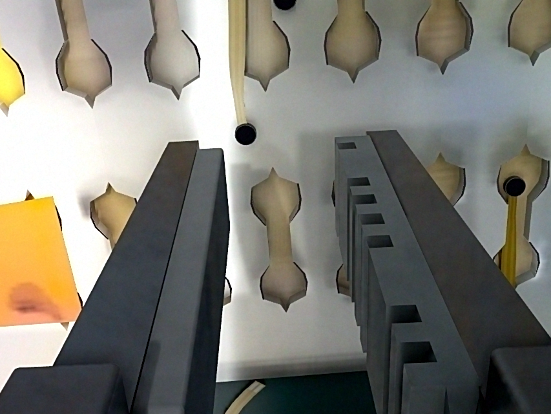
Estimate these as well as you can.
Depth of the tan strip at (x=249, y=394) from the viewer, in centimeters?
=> 14.9
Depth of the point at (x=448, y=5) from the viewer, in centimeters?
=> 10.7
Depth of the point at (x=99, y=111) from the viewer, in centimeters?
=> 11.1
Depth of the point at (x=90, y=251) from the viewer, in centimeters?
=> 12.3
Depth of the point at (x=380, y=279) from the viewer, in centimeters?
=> 4.7
